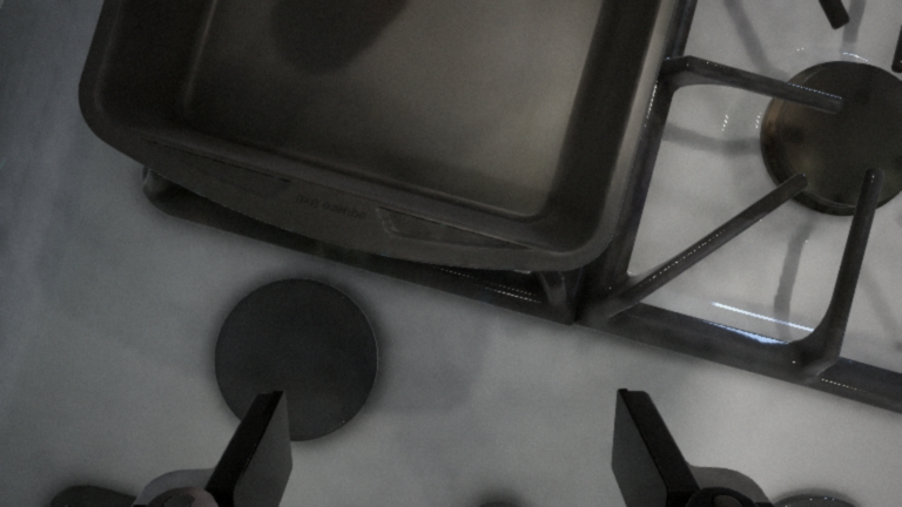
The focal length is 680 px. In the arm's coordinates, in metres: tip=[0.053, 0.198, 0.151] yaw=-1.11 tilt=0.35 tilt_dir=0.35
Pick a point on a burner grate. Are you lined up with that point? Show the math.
Burner grate: pixel (857, 380)
Where the gripper would land: (438, 342)
Gap right in the picture ≈ 0.205 m
Gap up in the picture ≈ -0.019 m
Picture right, in the arm's axes = (cos(yaw), sin(yaw)) = (cos(-1.11), sin(-1.11)) = (0.445, -0.896)
Picture up, in the arm's axes = (-sin(yaw), cos(yaw)) = (0.896, 0.445)
Move = gap right × picture right + gap up × picture up = 0.205 × (0.445, -0.896) + (-0.019) × (0.896, 0.445) = (0.074, -0.192) m
Goal = tip + move = (0.053, 0.198) + (0.074, -0.192) = (0.127, 0.006) m
Length of the move = √(0.074² + (-0.192)²) = 0.206 m
Lined up (within 0.02 m)? 0.206 ≥ 0.02, so no
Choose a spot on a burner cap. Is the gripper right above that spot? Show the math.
Burner cap: pixel (255, 339)
Where the gripper would land: (438, 342)
Gap right in the picture ≈ -0.089 m
Gap up in the picture ≈ 0.002 m
Picture right, in the arm's axes = (cos(yaw), sin(yaw)) = (cos(-1.11), sin(-1.11)) = (0.445, -0.896)
Picture up, in the arm's axes = (-sin(yaw), cos(yaw)) = (0.896, 0.445)
Move = gap right × picture right + gap up × picture up = -0.089 × (0.445, -0.896) + 0.002 × (0.896, 0.445) = (-0.038, 0.081) m
Goal = tip + move = (0.053, 0.198) + (-0.038, 0.081) = (0.015, 0.279) m
Length of the move = √((-0.038)² + 0.081²) = 0.089 m
Lined up (within 0.02 m)? 0.089 ≥ 0.02, so no
